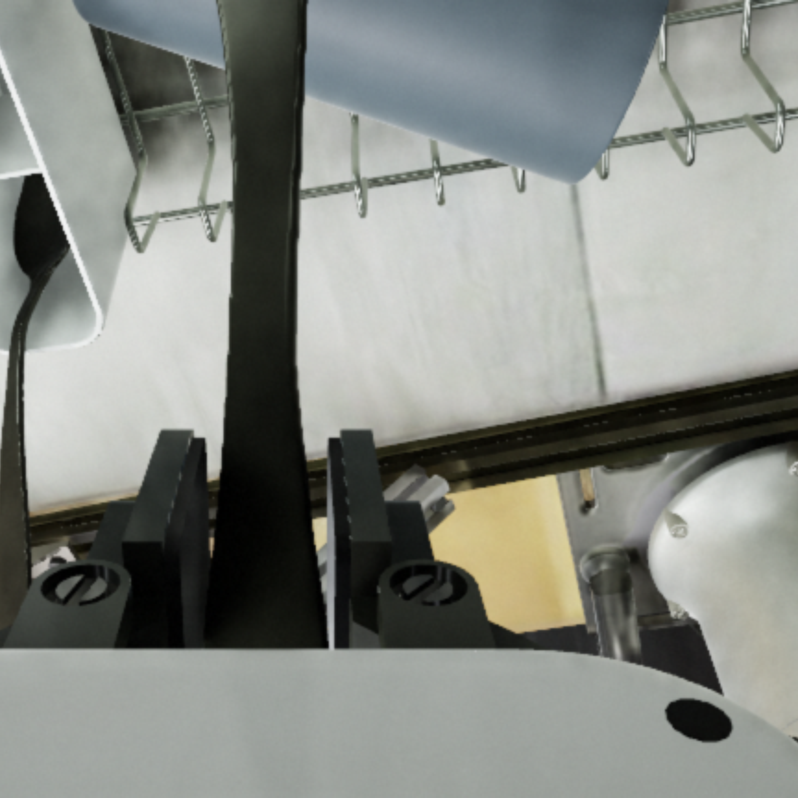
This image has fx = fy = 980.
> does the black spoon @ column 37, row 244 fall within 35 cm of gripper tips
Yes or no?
Yes
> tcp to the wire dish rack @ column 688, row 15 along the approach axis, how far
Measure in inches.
Approx. 7.4 in
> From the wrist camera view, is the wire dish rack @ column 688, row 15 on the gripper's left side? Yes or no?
No
